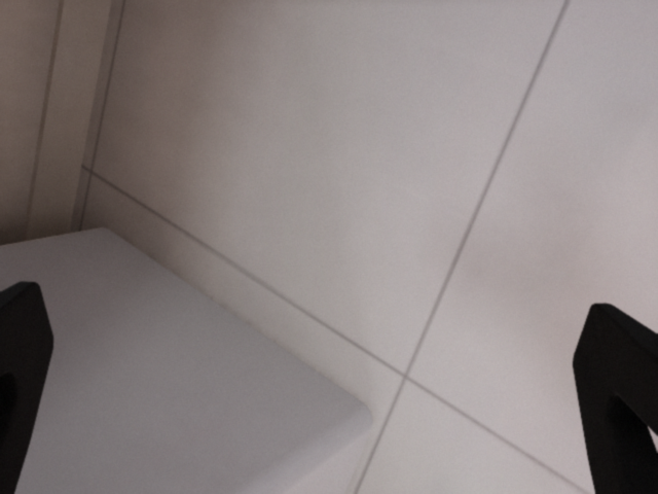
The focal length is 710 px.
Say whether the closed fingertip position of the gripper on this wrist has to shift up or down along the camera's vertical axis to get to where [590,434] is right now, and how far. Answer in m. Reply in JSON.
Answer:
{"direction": "down", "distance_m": 0.018}

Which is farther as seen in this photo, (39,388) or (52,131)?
(52,131)

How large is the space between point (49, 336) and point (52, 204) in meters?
1.091

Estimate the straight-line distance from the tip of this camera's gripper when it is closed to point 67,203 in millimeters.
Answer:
1124

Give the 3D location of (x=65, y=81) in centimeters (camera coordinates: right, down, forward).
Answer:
(-38.9, -24.4, 104.4)

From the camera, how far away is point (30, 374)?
11.1cm

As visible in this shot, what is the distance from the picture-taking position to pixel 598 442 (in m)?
0.110

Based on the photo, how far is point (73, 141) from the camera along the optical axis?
1.107 meters

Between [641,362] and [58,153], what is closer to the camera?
[641,362]

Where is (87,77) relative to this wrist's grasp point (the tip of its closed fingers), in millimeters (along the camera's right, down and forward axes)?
(-364, -269, 955)

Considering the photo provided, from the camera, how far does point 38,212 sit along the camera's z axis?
1.116 metres

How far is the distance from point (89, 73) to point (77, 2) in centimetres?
11.0

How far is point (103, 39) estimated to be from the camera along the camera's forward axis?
1.063 meters

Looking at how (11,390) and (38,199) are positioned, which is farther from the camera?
(38,199)

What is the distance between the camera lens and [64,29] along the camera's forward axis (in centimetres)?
100.2

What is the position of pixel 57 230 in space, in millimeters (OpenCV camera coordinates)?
(-448, -28, 1164)

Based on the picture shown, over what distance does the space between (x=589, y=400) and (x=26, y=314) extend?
0.090m

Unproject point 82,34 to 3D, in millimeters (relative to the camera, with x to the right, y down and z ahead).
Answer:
(-359, -309, 1030)

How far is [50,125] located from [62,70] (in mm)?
84

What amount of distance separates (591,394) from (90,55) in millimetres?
1072

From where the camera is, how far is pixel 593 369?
4.44 inches

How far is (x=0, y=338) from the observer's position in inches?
3.95

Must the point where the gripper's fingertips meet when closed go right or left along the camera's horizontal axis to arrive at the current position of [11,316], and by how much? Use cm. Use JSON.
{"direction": "left", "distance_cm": 4.4}

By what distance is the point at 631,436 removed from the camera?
0.106 metres
